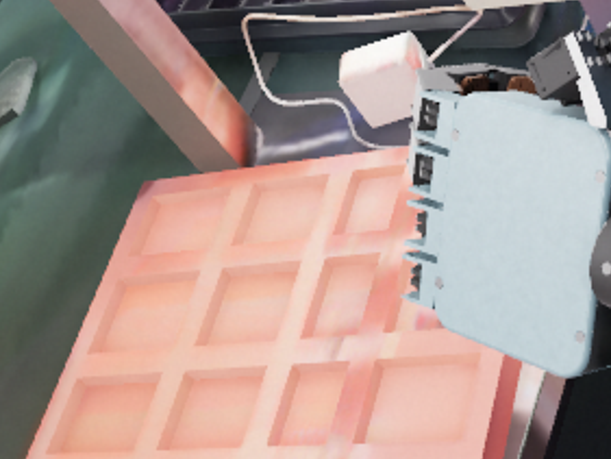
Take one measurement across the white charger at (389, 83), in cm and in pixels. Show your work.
Actual size ≈ 5.7 cm
Opposite edges: (376, 43), (401, 119)
Size in pixels = √((401 - 376)² + (119 - 43)²) = 80 px
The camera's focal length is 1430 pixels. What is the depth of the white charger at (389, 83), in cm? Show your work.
Depth = focal length · actual size / size in pixels = 1430 · 5.7 / 80 = 101.9 cm
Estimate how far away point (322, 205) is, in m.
0.961
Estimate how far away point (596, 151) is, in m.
0.572
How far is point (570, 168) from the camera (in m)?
0.581
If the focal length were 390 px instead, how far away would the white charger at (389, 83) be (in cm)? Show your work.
Depth = focal length · actual size / size in pixels = 390 · 5.7 / 80 = 27.8 cm
